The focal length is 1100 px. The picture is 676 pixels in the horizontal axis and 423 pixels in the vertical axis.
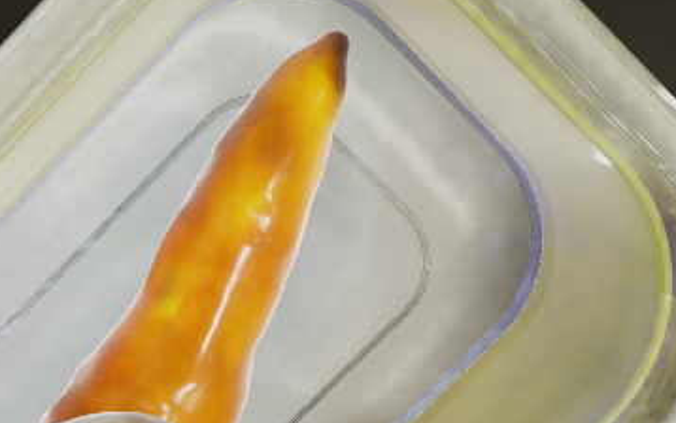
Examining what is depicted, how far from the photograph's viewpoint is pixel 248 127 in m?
0.210

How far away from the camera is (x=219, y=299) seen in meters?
0.204

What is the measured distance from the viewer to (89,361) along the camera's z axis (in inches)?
8.24

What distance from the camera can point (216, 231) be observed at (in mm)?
205

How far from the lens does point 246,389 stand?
0.705ft

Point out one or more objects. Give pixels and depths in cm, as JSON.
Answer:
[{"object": "carrot", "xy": [159, 369], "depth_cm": 20.1}]

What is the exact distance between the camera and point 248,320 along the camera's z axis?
209 mm
